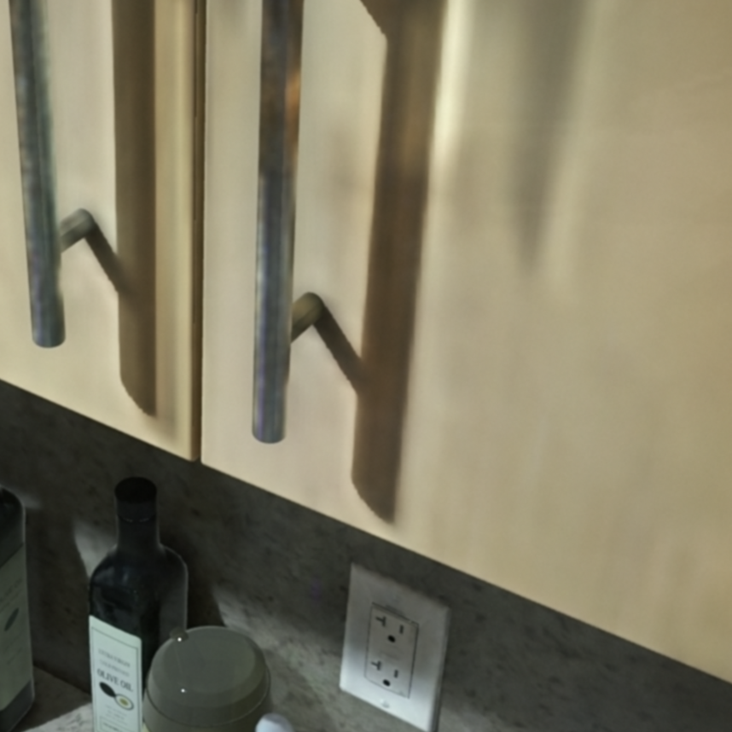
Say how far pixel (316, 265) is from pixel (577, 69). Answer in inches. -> approx. 4.7 inches
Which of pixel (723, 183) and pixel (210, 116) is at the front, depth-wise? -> pixel (723, 183)
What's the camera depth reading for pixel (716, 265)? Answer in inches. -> approx. 18.6 inches
